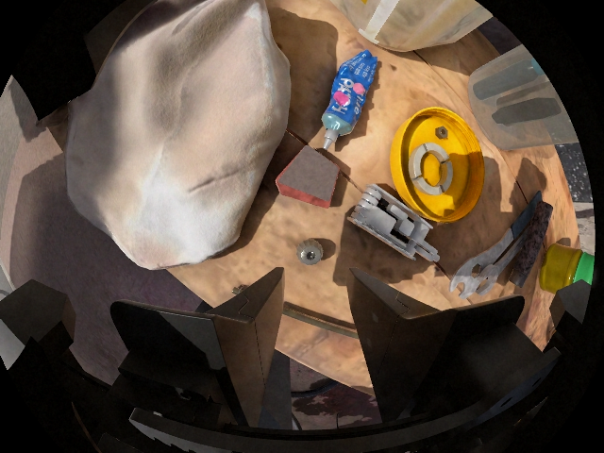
The camera sees the flat wrench at (461, 271) at a depth of 17.3cm.
The distance between the lens and the blue squeezed tube at (344, 95) is 13.7cm.
In this image, the depth of the surface at (395, 183) is roughly 15.5cm.
The silver double open end wrench at (493, 274) has a depth from the camera of 17.0cm.
The straight-line distance between the skewer end nut at (304, 250) and the flat wrench at (461, 271) is 15.3cm.
As far as I can tell, the skewer end nut at (304, 250) is 14.8cm from the camera.
The mottled dark cylinder at (520, 267) is at a depth of 16.4cm.
